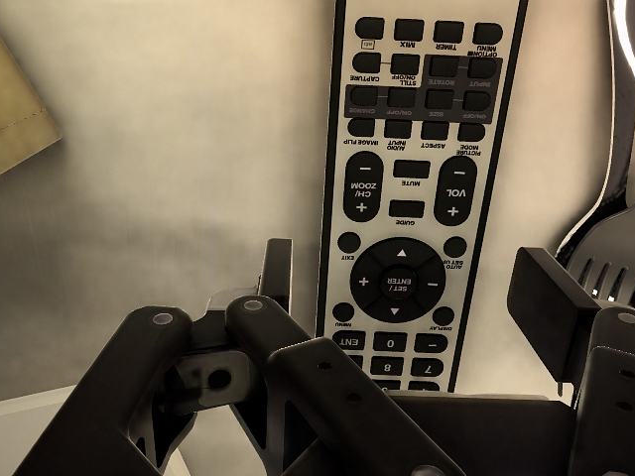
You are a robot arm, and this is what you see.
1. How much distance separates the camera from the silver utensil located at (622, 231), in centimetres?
18.3
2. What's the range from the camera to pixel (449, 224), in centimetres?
16.7
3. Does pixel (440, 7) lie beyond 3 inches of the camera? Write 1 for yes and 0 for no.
1
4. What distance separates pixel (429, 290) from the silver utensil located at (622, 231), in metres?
0.068
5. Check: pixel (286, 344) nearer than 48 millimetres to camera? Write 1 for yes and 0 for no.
0
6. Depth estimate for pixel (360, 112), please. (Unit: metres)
0.155
